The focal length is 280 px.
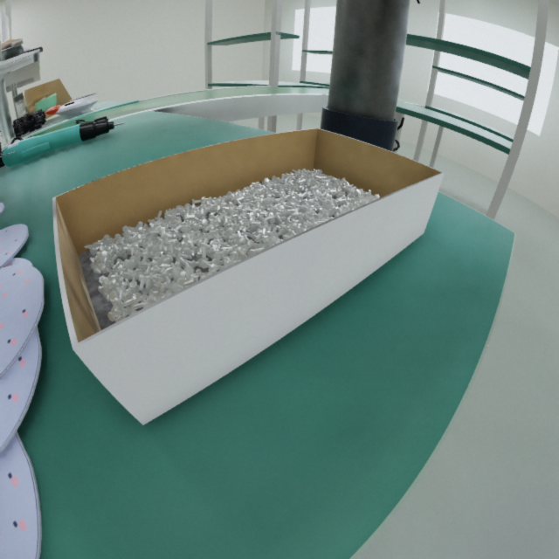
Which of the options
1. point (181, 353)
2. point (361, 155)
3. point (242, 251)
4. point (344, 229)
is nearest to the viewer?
point (181, 353)

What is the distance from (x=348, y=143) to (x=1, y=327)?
0.227 meters

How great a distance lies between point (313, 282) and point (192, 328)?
4.5 centimetres

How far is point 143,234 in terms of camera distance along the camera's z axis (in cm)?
12.3

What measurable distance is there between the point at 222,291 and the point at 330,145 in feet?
0.537

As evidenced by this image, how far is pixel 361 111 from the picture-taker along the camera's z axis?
1.391 feet

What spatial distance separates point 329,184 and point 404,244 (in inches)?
2.57

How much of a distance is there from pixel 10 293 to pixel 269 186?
0.161 m

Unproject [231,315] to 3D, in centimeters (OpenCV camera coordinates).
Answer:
(-1.3, 1.0, 7.4)

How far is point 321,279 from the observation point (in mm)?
98

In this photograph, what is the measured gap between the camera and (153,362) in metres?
0.062

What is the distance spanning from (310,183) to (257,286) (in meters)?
0.120

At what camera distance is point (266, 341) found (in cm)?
9.5

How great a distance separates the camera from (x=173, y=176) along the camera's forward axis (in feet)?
0.447

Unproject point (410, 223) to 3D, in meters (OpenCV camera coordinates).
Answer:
(0.068, -0.029, 0.134)

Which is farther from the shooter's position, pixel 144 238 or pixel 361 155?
pixel 361 155

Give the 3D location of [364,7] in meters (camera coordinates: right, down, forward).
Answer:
(0.141, -0.449, 0.294)

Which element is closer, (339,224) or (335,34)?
(339,224)

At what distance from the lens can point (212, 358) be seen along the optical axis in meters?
0.079

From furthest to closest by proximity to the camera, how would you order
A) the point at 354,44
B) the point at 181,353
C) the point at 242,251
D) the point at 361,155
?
the point at 354,44, the point at 361,155, the point at 242,251, the point at 181,353

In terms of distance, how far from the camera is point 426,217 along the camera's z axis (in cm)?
15.1

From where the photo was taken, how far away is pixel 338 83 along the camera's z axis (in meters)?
0.415

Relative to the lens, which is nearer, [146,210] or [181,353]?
[181,353]
